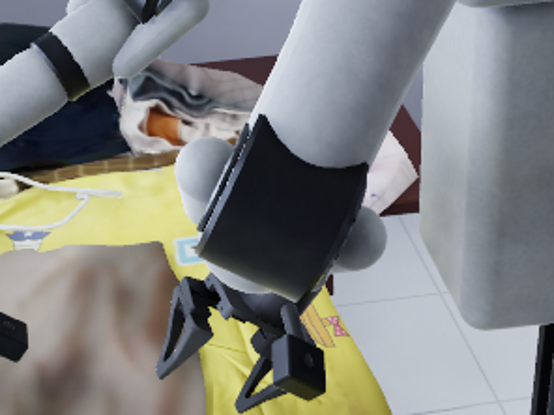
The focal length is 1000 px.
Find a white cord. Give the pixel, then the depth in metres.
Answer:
(94,193), 1.284 metres

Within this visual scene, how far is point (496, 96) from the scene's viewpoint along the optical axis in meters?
0.725

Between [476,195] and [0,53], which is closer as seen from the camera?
[476,195]

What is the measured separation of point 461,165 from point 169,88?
77.3cm

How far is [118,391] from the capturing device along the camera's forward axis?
98.2cm

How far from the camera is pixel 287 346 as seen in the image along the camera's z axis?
0.796m

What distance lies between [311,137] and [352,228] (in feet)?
0.183

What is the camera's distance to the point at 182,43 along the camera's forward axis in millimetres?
2450

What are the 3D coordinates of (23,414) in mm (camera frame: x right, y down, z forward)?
(-245, 200, 952)

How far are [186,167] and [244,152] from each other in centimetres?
4.0

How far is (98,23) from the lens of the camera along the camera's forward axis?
35.15 inches

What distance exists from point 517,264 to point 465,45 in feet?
0.586

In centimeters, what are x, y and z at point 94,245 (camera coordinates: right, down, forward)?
(-22.9, 4.8, 124.2)

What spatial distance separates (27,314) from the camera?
1.112 m

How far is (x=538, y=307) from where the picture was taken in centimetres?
81.9

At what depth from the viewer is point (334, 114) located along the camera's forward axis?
489 mm
